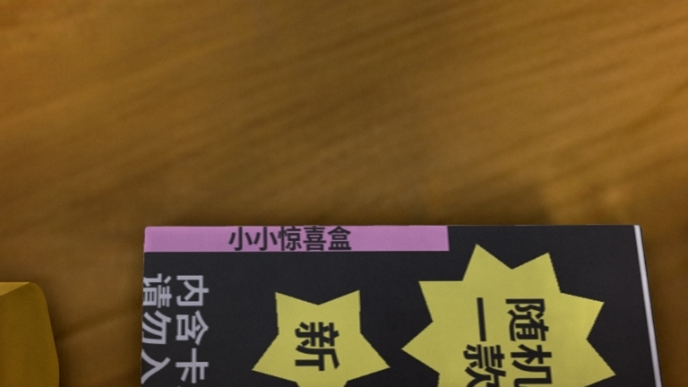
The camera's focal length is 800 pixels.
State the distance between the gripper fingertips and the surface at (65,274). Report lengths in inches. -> 1.7 in
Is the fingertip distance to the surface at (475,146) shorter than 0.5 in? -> no
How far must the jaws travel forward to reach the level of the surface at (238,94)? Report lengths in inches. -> 1.3 in
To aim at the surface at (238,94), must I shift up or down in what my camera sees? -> up
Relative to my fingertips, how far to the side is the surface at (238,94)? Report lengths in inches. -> 0.8 in to the left
